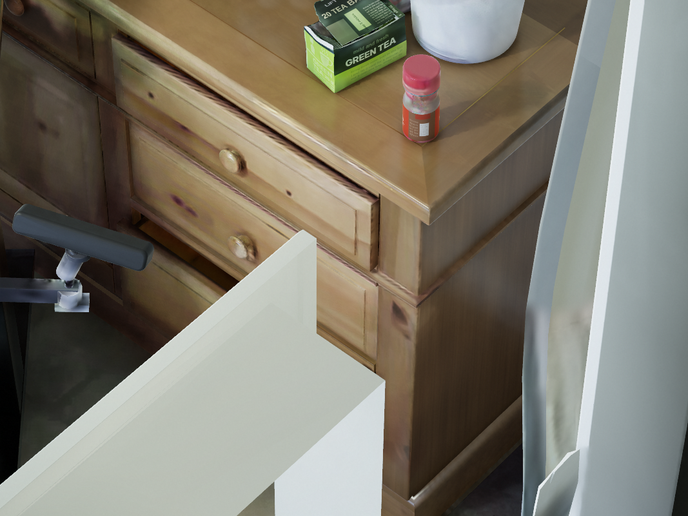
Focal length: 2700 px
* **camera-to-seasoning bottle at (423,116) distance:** 3.9 m.
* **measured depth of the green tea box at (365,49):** 3.9 m.
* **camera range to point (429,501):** 4.5 m.
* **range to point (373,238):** 4.0 m.
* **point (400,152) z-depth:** 3.9 m.
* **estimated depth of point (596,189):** 3.1 m.
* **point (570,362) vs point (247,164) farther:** Point (247,164).
